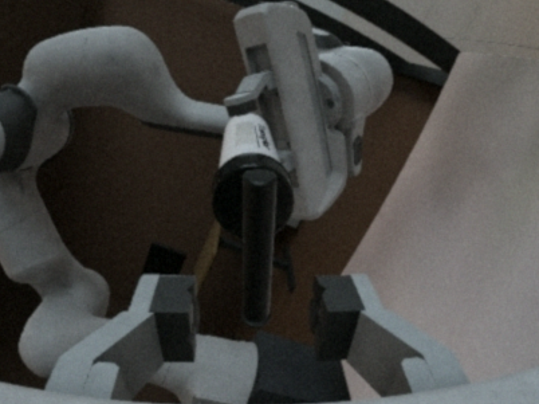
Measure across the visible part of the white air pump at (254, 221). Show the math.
Actual size ≈ 3.2 cm
Opposite edges: (217, 221), (287, 221)
Size in the image = 287 - 217 = 70 px
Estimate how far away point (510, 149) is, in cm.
28.3
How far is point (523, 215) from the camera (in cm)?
24.9
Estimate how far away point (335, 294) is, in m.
0.085
